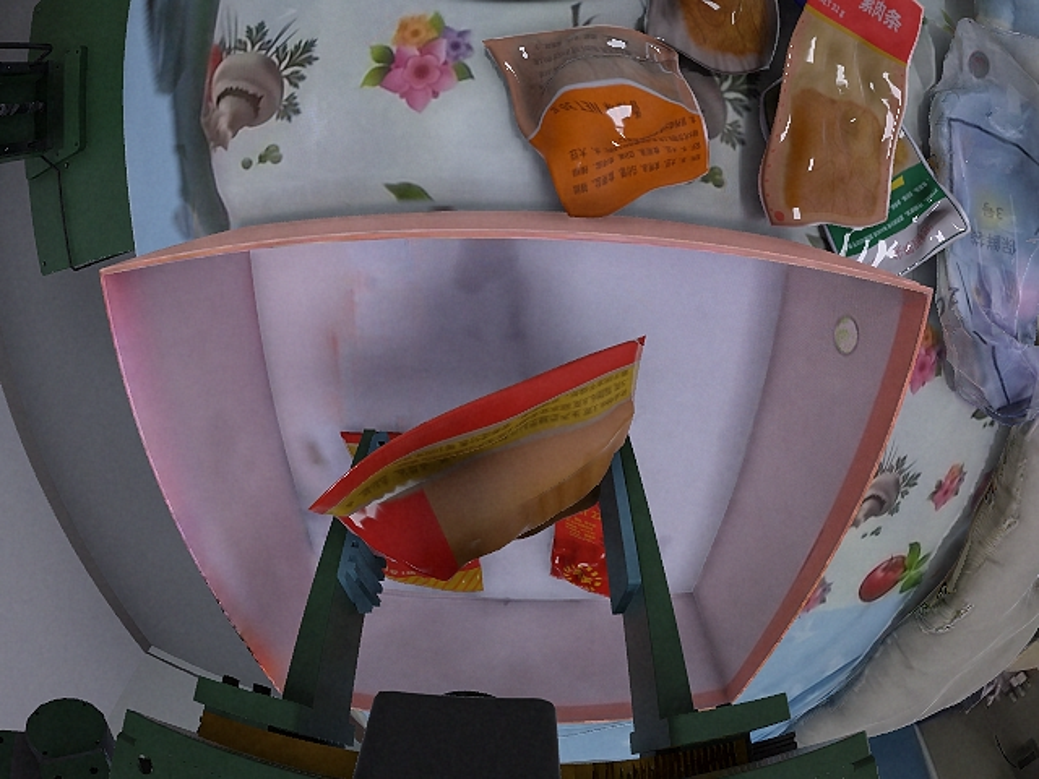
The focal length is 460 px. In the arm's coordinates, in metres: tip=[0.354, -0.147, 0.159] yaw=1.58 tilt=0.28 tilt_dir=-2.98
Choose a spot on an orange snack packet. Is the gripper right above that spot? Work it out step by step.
Orange snack packet: at (646, 137)
Spot straight below the gripper: (516, 328)
Offset right in the picture ~ 0.060 m
Offset up in the picture ~ 0.100 m
Picture right, in the arm's axes = (cos(yaw), sin(yaw)) = (cos(1.58), sin(1.58)) = (-0.009, 1.000)
Picture up, in the arm's axes = (-sin(yaw), cos(yaw)) = (-1.000, -0.009)
Move = offset right * picture right + offset up * picture up = 0.060 * (-0.009, 1.000) + 0.100 * (-1.000, -0.009) = (-0.101, 0.059) m
Target = tip + move = (0.354, -0.147) + (-0.101, 0.059) = (0.253, -0.088) m
Length of the move = sqrt((-0.101)**2 + 0.059**2) = 0.117 m
Lined up (within 0.02 m)? 0.117 >= 0.02, so no
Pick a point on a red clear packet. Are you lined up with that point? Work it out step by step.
Red clear packet: at (836, 153)
Spot straight below the gripper: (516, 328)
Offset right in the picture ~ 0.161 m
Offset up in the picture ~ 0.109 m
Picture right, in the arm's axes = (cos(yaw), sin(yaw)) = (cos(1.58), sin(1.58)) = (-0.009, 1.000)
Picture up, in the arm's axes = (-sin(yaw), cos(yaw)) = (-1.000, -0.009)
Move = offset right * picture right + offset up * picture up = 0.161 * (-0.009, 1.000) + 0.109 * (-1.000, -0.009) = (-0.110, 0.160) m
Target = tip + move = (0.354, -0.147) + (-0.110, 0.160) = (0.244, 0.013) m
Length of the move = sqrt((-0.110)**2 + 0.160**2) = 0.194 m
Lined up (within 0.02 m)? 0.194 >= 0.02, so no
